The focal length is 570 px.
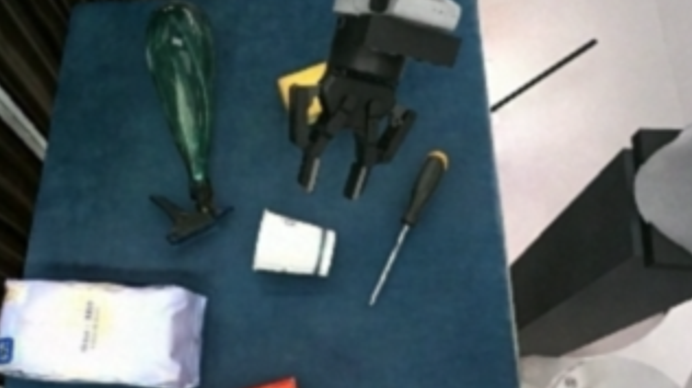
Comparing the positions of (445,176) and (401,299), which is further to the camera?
(445,176)

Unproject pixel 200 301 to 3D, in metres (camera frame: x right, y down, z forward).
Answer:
(-0.177, 0.130, 0.661)

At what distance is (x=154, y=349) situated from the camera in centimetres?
59.4

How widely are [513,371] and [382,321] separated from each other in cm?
15.0

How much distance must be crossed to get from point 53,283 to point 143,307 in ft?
0.390

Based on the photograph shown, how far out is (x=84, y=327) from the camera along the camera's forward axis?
59.6cm

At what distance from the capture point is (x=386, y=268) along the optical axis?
697mm

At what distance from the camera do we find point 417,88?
0.819 meters

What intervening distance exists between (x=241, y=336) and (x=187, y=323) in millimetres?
69

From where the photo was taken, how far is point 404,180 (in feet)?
2.488

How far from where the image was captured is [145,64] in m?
0.828

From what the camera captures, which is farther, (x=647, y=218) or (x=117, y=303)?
(x=647, y=218)

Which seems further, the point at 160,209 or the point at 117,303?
the point at 160,209

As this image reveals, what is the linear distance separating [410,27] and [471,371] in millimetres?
375

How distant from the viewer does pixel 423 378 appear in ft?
2.138

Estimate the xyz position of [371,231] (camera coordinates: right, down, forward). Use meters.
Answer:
(0.026, 0.049, 0.727)

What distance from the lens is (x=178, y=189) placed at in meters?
0.742

